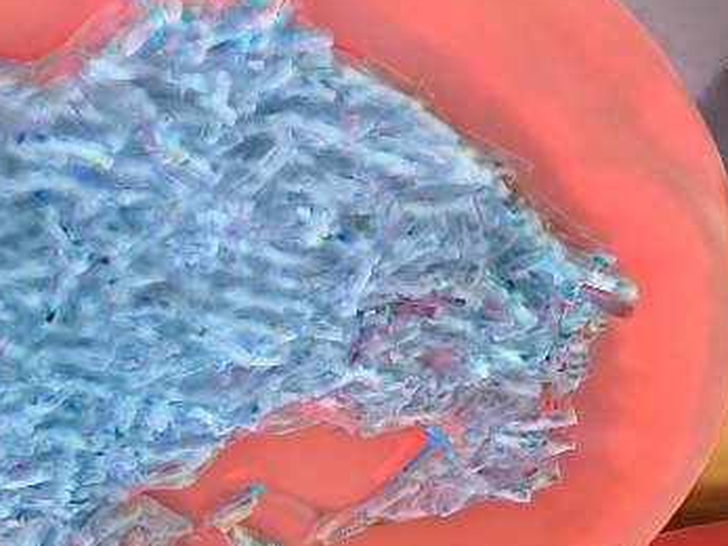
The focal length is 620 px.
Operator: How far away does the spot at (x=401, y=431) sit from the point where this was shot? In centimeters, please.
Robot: 15.1 cm
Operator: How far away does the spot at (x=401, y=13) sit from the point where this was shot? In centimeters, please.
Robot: 9.3 cm
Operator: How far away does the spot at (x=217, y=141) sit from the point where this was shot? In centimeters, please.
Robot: 10.3 cm
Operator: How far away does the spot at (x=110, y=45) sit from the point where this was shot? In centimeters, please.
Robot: 9.6 cm
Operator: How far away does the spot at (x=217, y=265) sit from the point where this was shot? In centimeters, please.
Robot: 11.3 cm
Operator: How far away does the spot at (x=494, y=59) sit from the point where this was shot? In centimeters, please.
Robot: 9.6 cm
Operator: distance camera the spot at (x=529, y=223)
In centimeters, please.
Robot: 10.9 cm
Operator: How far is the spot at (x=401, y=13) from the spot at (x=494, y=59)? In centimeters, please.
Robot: 1.6 cm
